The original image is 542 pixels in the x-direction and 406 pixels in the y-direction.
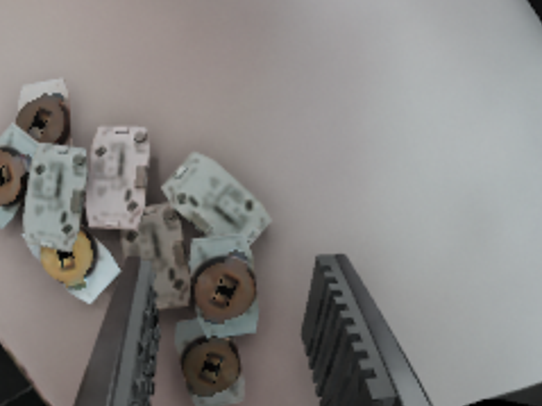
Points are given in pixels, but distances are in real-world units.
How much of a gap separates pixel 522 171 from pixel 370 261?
7.9 cm

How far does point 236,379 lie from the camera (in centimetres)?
11.7

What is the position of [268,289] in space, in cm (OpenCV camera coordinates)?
(0.0, 2.6, 12.2)

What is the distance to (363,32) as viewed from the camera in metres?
0.133

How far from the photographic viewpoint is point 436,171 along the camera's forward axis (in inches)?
5.31

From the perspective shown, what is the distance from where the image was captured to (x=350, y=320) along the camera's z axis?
7.0cm

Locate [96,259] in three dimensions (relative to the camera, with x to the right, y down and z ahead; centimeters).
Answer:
(-5.2, 1.7, 11.1)

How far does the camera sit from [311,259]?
0.410ft

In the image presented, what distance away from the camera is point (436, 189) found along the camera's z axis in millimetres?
135

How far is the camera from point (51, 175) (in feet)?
0.337

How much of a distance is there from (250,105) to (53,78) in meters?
0.065

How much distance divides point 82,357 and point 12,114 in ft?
0.272

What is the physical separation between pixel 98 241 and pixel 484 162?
0.454ft

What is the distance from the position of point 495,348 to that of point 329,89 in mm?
118

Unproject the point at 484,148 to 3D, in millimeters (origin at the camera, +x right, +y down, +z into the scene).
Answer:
(83, -21, 140)

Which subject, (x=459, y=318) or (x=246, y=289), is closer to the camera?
(x=246, y=289)

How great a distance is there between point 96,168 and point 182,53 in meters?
0.046

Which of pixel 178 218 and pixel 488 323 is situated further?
pixel 488 323

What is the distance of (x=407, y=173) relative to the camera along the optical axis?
13.3cm

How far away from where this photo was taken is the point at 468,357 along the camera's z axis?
135mm
